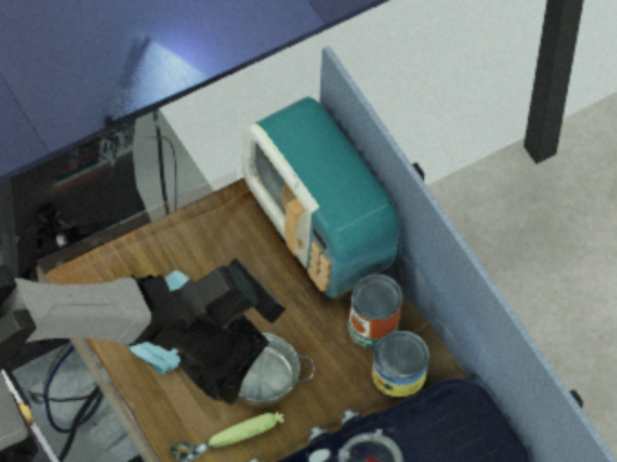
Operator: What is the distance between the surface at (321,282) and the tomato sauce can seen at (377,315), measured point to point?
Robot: About 0.11 meters.
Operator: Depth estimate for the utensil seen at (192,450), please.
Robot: That's 4.03 meters.
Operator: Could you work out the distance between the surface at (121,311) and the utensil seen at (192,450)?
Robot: Roughly 0.38 meters.
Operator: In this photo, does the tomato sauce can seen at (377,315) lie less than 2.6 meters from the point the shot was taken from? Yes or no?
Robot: No
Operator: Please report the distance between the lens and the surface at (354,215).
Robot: About 4.03 meters.
